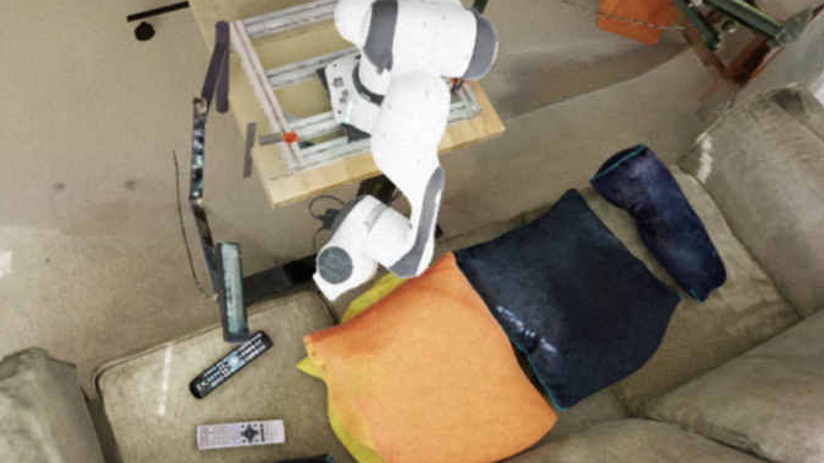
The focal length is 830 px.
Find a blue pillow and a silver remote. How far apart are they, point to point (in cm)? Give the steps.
Blue pillow: at (557, 293), depth ≈ 190.2 cm
Silver remote: at (242, 437), depth ≈ 181.8 cm
Difference across the image ≈ 77.9 cm
Depth difference = 190.2 - 181.8 = 8.4 cm
Distance = √(difference across the image² + depth difference²) = √(77.9² + 8.4²) = 78.4 cm
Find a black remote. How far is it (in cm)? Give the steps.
Pixel: (248, 351)
Opposite edges: (191, 393), (268, 336)
Apparent size = √((268 - 191)² + (393 - 336)²) = 96 px
True size ≈ 21.6 cm
Depth = focal length × true size / apparent size = 830 × 21.6 / 96 = 186.8 cm
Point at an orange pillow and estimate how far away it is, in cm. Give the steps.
Pixel: (431, 319)
Opposite edges: (348, 432), (507, 337)
Apparent size = √((507 - 348)² + (432 - 337)²) = 185 px
True size ≈ 40.8 cm
Depth = focal length × true size / apparent size = 830 × 40.8 / 185 = 183.0 cm
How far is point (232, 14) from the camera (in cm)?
207.9
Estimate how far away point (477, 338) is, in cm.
180.5
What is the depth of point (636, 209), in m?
2.12
